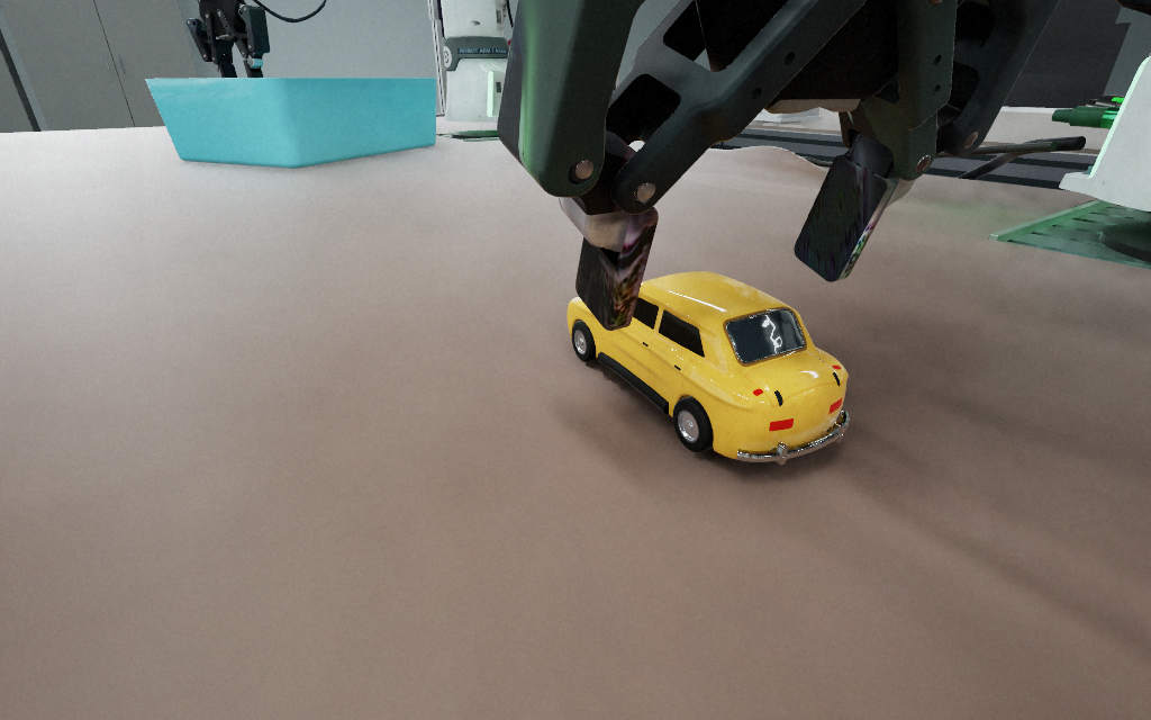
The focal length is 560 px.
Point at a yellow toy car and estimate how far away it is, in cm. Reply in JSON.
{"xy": [749, 402], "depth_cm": 14.9}
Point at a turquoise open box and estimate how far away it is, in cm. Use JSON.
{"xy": [337, 125], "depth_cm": 74.8}
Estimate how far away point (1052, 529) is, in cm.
14.1
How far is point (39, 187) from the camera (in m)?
0.601
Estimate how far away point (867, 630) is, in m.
0.115
